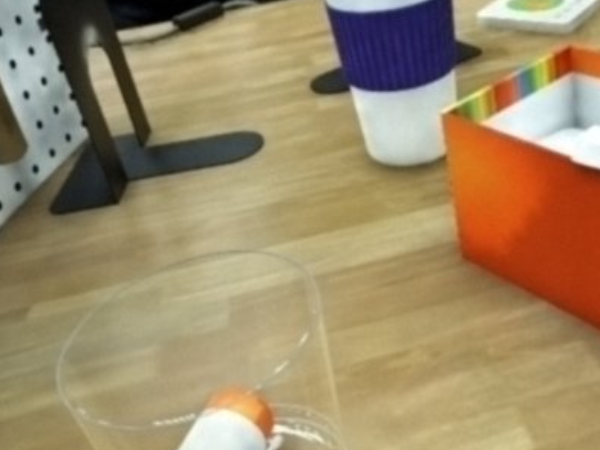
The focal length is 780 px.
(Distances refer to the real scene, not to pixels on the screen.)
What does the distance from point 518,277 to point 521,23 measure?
1.278ft

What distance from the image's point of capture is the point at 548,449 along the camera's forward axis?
0.32m

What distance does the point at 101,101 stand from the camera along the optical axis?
77.5 cm

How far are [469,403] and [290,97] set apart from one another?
15.73 inches

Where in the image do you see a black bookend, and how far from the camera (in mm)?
[112, 166], 593 mm

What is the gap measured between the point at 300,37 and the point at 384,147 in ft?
1.05

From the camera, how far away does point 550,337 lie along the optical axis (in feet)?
1.23

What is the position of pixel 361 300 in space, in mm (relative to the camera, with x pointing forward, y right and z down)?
(435, 36, 41)

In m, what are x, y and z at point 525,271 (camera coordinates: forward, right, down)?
(0.399, 0.119, 0.025)

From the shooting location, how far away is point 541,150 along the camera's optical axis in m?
0.34

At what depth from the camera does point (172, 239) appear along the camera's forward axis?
53.6 cm

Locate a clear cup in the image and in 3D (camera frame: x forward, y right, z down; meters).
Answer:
(192,320), at (0.346, -0.042, 0.039)

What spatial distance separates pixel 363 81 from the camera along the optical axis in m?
0.51

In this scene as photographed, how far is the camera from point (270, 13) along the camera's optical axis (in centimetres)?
91.6

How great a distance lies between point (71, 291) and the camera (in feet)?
1.68
